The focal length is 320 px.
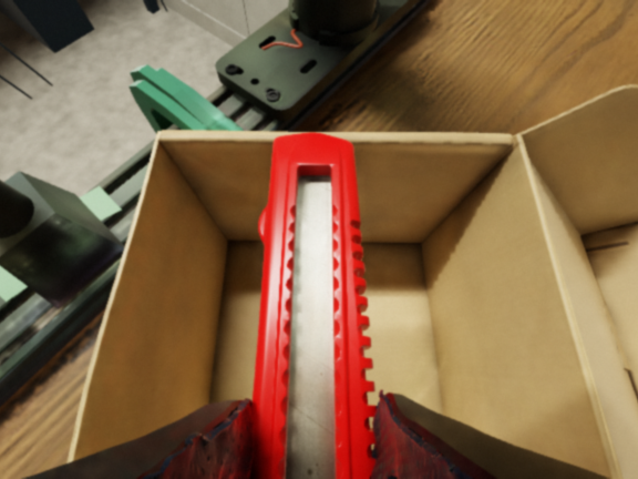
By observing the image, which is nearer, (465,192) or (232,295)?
(465,192)

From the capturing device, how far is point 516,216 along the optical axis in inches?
4.76

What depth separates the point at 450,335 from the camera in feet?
0.556

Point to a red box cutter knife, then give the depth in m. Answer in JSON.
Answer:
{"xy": [319, 277], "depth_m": 0.077}

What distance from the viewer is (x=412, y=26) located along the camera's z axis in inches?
11.79

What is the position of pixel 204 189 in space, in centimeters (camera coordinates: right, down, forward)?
(-5.5, -2.4, 14.8)

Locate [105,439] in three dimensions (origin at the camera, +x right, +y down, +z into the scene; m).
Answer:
(-0.063, 0.059, 0.091)

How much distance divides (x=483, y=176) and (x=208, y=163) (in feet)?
0.390

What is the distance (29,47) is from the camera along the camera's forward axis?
1302 mm

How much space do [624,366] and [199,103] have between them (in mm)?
290

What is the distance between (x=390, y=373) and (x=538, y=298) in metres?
0.097

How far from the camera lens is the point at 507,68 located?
0.924ft

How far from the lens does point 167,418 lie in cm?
12.7

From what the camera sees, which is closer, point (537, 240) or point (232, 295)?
point (537, 240)

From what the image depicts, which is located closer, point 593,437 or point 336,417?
point 336,417

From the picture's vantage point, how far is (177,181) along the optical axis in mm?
133

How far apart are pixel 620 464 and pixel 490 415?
0.052m

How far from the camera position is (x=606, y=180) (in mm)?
155
